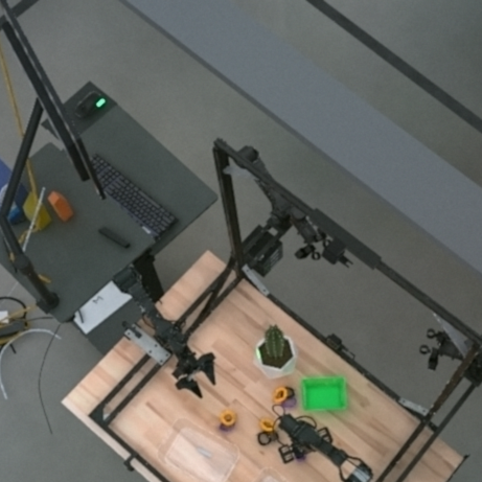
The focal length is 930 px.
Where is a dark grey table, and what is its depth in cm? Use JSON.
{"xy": [98, 225], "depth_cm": 341.9}
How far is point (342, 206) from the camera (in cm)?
458.3
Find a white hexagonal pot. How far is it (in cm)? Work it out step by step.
Pixel: (281, 352)
Endpoints: (260, 340), (293, 370)
Span in pixels = √((293 − 260)² + (370 − 340)²) = 45 px
Real span ≈ 16.1 cm
Depth = focal length × real span ÷ span in pixels = 930 × 16.1 ÷ 45 = 332.7 cm
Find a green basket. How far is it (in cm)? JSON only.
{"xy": [315, 395], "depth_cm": 335.3}
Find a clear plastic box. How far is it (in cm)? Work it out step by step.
Pixel: (213, 473)
Endpoints: (166, 436), (231, 472)
Span in pixels = √((231 − 166)² + (472 − 436)²) = 74 px
Real span ≈ 26.2 cm
Depth = focal length × real span ÷ span in pixels = 930 × 26.2 ÷ 74 = 329.3 cm
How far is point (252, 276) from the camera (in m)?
3.443
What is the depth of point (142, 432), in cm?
328.0
